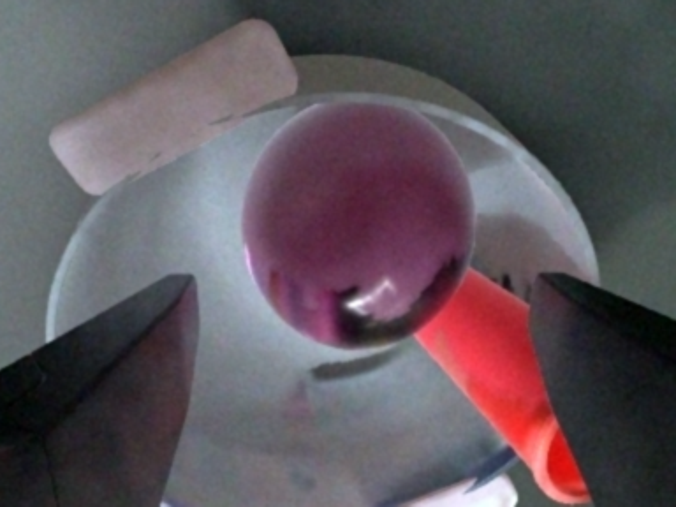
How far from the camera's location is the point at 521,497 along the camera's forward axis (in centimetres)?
26.1

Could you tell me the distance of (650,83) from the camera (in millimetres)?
182

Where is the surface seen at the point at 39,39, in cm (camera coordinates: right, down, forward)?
(-7.0, -5.0, 15.7)

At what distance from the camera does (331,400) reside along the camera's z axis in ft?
0.686

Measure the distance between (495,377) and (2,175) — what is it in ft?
0.427

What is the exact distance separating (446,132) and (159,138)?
0.260 feet

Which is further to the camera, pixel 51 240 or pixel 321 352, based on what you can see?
pixel 321 352

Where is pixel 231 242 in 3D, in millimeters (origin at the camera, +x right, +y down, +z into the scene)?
(-29, -3, 187)

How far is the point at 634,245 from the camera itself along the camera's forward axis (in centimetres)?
20.8

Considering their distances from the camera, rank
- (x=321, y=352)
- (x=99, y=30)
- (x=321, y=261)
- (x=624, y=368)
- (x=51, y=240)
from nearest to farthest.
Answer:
(x=624, y=368) → (x=321, y=261) → (x=99, y=30) → (x=51, y=240) → (x=321, y=352)

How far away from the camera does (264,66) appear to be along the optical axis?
114 mm

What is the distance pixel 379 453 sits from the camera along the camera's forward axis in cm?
19.7

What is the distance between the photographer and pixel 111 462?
7.2 cm

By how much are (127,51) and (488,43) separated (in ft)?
0.289

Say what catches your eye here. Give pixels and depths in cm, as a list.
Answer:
- purple round toy [315,203]: 11.7 cm

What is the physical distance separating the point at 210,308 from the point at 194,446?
0.125 ft

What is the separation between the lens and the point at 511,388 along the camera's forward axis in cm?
13.4

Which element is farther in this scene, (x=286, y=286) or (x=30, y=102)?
(x=30, y=102)
